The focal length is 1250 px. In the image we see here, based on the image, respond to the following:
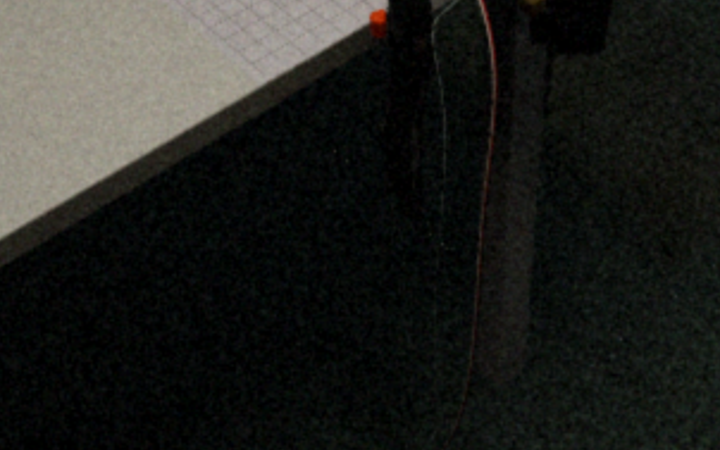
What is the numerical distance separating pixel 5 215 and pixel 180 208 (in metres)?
0.98

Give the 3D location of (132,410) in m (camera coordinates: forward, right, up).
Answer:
(1.583, -0.286, -0.234)

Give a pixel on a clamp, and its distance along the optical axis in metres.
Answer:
(401, 132), 0.908 metres

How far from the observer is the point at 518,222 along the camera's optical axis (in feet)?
4.39

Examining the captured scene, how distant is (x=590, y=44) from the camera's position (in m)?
1.04

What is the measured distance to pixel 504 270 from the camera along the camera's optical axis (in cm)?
138.8

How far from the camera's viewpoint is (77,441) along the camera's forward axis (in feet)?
5.11

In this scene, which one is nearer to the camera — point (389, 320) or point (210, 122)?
point (210, 122)

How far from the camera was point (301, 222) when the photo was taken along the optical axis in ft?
5.80

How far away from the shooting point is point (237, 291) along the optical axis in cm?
169.6

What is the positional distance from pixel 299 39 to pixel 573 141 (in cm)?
99.5

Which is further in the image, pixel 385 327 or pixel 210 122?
pixel 385 327

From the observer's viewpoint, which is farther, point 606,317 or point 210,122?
point 606,317

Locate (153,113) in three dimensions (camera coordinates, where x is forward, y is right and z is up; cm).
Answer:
(87.0, -14.2, 7.7)

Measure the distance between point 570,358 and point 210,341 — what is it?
0.47m

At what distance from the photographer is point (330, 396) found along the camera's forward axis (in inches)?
62.15

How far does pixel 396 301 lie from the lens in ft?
5.48

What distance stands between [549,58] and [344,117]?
86.6cm
